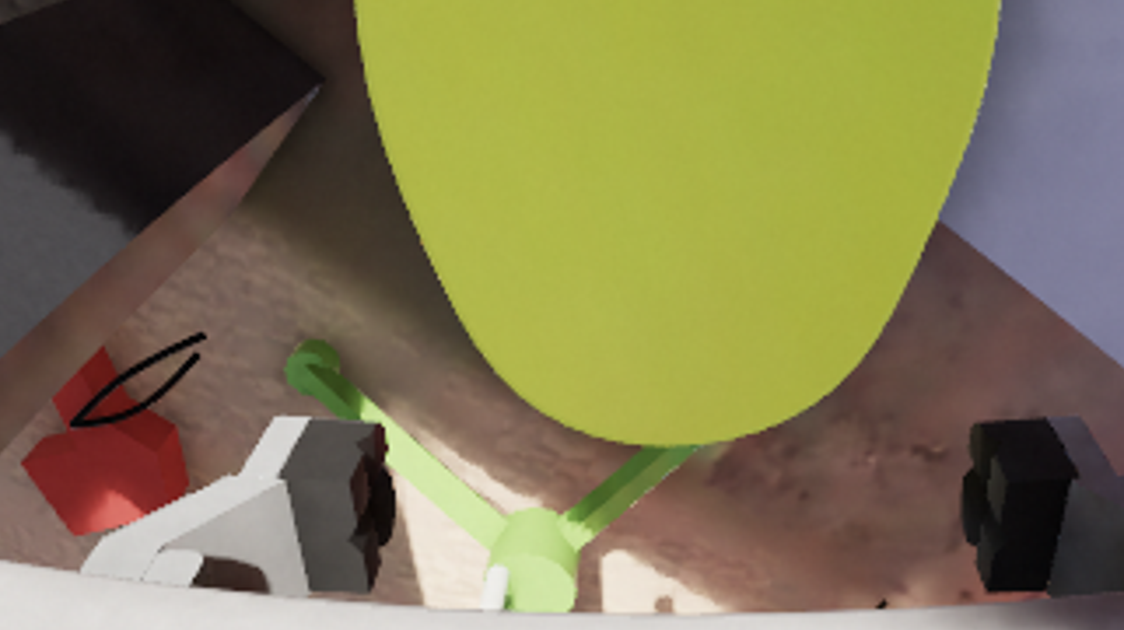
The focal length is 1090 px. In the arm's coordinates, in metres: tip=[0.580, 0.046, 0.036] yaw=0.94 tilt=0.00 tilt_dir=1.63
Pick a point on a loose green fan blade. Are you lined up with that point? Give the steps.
Loose green fan blade: pixel (691, 141)
Going straight down, the gripper lands at: (677, 375)
Error right in the picture ≈ 0.002 m
Error up in the picture ≈ 0.038 m
Picture right, in the arm's axes = (cos(yaw), sin(yaw)) = (cos(0.94), sin(0.94)) = (0.590, 0.808)
Picture up, in the arm's axes = (-sin(yaw), cos(yaw)) = (-0.808, 0.590)
Move = error right * picture right + error up * picture up = 0.002 * (0.590, 0.808) + 0.038 * (-0.808, 0.590) = (-0.030, 0.024) m
Goal = tip + move = (0.580, 0.046) + (-0.030, 0.024) = (0.550, 0.070) m
Length of the move = sqrt((-0.030)^2 + 0.024^2) = 0.038 m
Lined up (within 0.02 m)? 0.038 >= 0.02, so no
